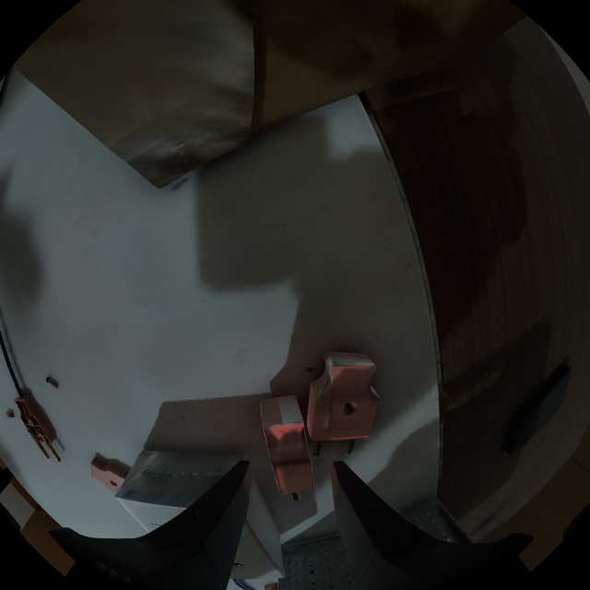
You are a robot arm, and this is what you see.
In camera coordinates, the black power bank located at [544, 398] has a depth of 6.3 in.
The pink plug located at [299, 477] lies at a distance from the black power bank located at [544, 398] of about 11.2 in.
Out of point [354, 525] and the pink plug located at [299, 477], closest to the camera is point [354, 525].
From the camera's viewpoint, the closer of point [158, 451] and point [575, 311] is point [158, 451].
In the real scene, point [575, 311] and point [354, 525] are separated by 13.8 in, point to point.
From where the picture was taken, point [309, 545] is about 5.5 in away.
